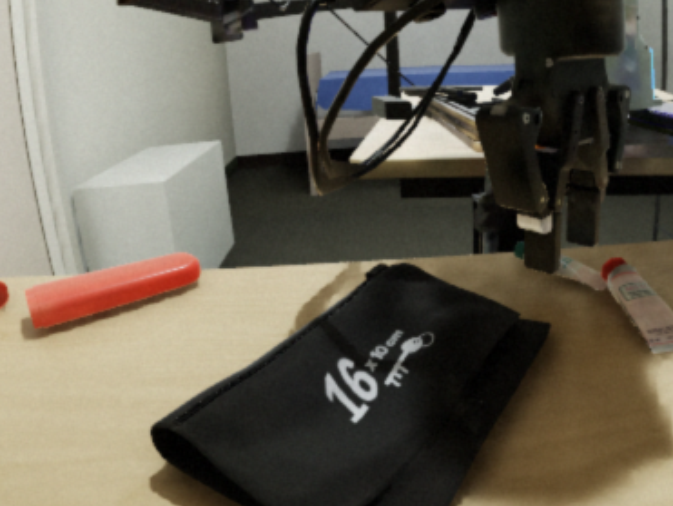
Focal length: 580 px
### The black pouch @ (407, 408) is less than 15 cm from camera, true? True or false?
False.

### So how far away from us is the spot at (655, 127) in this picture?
Around 70.8 cm.

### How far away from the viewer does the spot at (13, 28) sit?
Around 167.3 cm.

